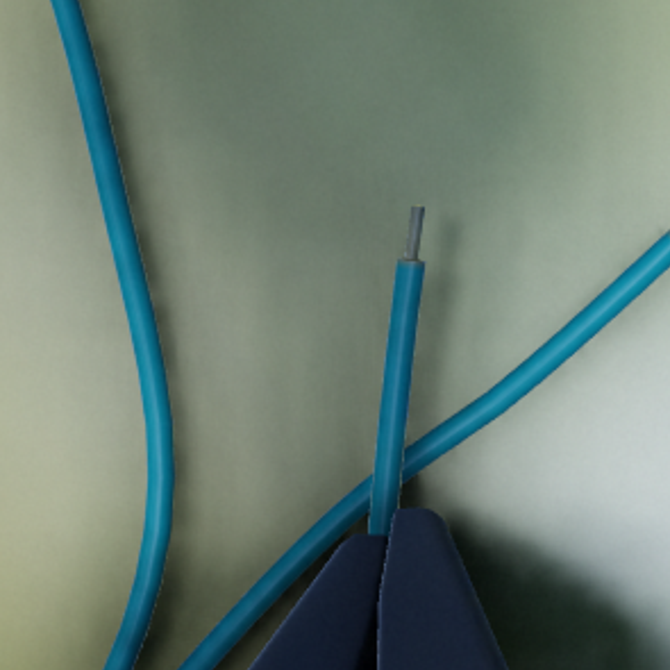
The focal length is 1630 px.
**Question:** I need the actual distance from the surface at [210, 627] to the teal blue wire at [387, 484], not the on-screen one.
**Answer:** 20mm

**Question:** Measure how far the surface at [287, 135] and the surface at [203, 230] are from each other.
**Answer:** 10mm

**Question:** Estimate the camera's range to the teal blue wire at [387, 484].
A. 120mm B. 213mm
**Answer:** A

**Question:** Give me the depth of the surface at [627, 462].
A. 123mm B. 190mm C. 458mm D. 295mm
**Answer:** A

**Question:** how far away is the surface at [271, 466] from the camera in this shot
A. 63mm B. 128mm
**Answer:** B

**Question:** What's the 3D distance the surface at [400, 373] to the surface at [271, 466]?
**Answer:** 15mm

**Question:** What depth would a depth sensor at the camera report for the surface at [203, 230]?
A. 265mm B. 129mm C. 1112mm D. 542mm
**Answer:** B

